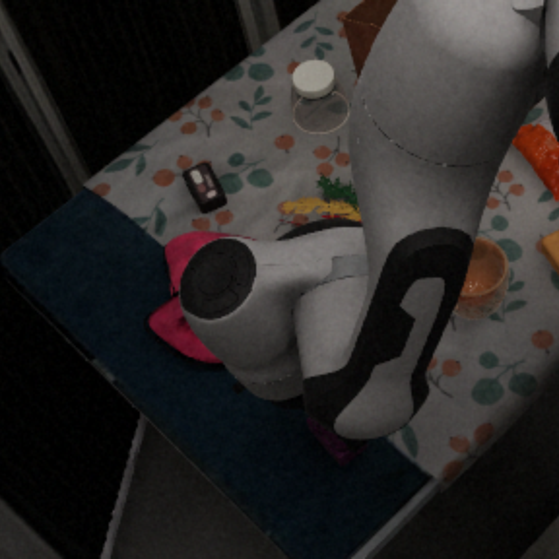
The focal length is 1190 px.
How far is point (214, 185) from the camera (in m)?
1.46
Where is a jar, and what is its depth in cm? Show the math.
Position in the image: (332, 113)
Edges: (291, 113), (349, 101)
Apparent span = √((349 - 291)² + (113 - 101)²) = 59 px
Real span ≈ 7.5 cm
Depth = focal length · real span / apparent span = 1190 · 7.5 / 59 = 151.3 cm
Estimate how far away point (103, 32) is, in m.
1.61
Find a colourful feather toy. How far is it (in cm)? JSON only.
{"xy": [344, 189], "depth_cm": 143.4}
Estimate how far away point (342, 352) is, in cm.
90.9
